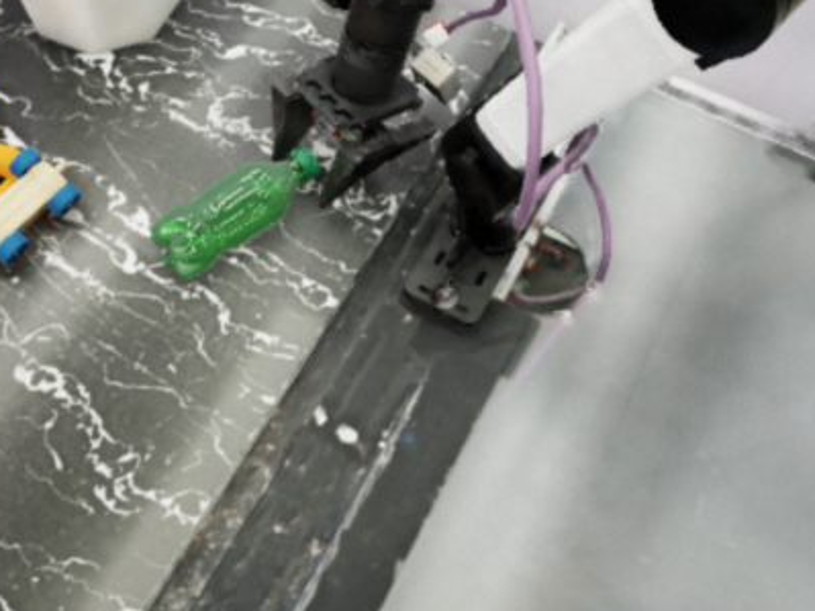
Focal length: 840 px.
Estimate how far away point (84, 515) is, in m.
0.656
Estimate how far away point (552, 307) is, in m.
0.767
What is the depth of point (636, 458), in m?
0.686
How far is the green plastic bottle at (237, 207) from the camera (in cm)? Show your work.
Real size ≈ 15.0 cm
Edge pixels: (163, 254), (306, 166)
Size in pixels = √((306 − 163)² + (254 − 166)²) = 168 px
Distance from the camera = focal length × real size ÷ size in pixels = 840 × 15.0 ÷ 168 = 75.0 cm
